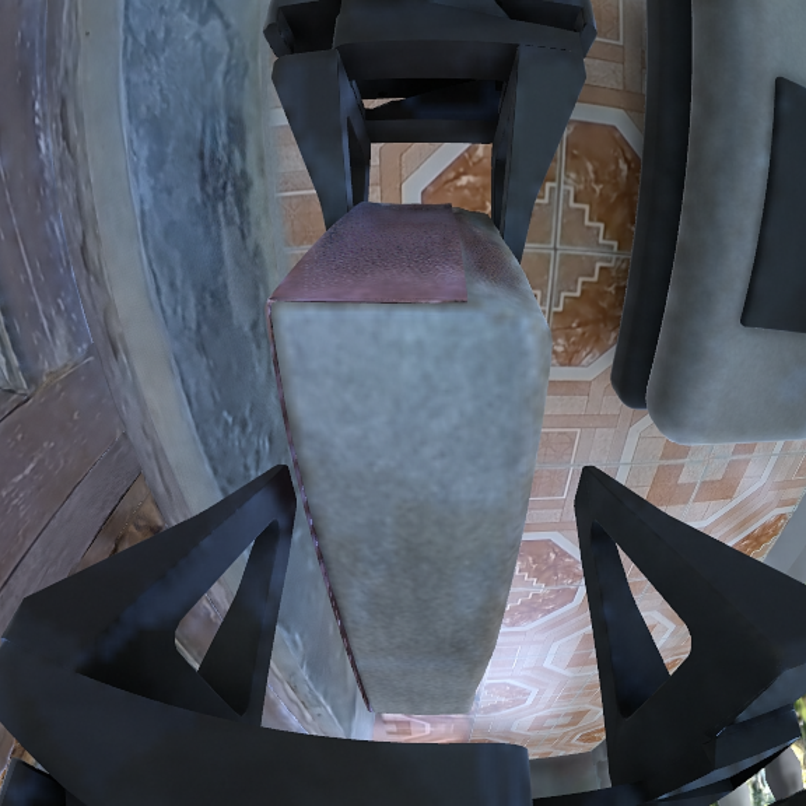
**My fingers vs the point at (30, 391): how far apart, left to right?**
Approximately 210 mm left.

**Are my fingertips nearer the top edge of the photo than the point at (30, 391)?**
No.

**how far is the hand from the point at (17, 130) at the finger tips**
I estimate 262 mm.

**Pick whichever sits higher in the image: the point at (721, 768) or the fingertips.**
In the image, the fingertips appear higher than the point at (721, 768).

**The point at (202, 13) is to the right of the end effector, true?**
No.

